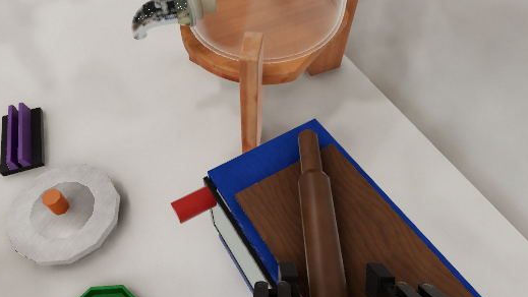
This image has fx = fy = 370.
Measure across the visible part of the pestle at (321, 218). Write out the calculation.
Real size: about 1.9 cm
Edges: (302, 221), (335, 217)
Size in pixels = sqrt((335 - 302)^2 + (221 - 217)^2) = 33 px
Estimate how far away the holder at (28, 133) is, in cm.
43.2
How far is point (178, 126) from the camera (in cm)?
42.8
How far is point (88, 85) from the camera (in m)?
0.471
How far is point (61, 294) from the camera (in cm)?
33.0
